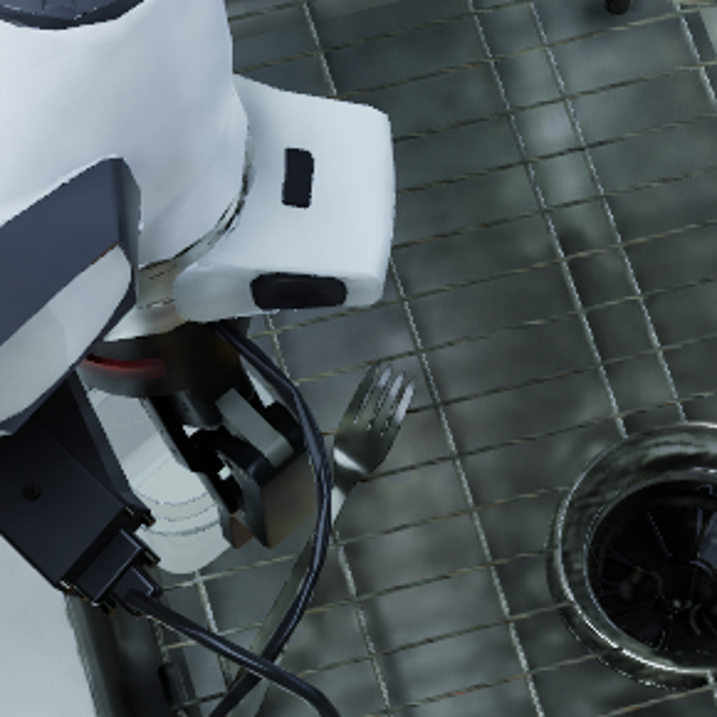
**Question:** Which one is closer up, the fork located at (x=362, y=456) or the surface at (x=16, y=129)? Tell me briefly.
**Answer:** That's the surface at (x=16, y=129).

**Question:** depth check: the surface at (x=649, y=3) beyond the surface at (x=362, y=184)?
**Answer:** Yes.

**Question:** Estimate depth: the surface at (x=708, y=233). Measure in m. Tell me briefly.
**Answer:** Looks like 1.87 metres.

**Question:** what depth is the surface at (x=703, y=441) at
Measure in m. Tell me briefly.
**Answer:** Its depth is about 1.83 metres.

**Question:** Is the surface at (x=629, y=700) in excess of 4 metres from the lens?
**Answer:** No.

**Question:** If I drew a straight line from the surface at (x=708, y=233) to the fork located at (x=362, y=456), how long would it be, in m? Tell me briefly.
**Answer:** ~0.21 metres

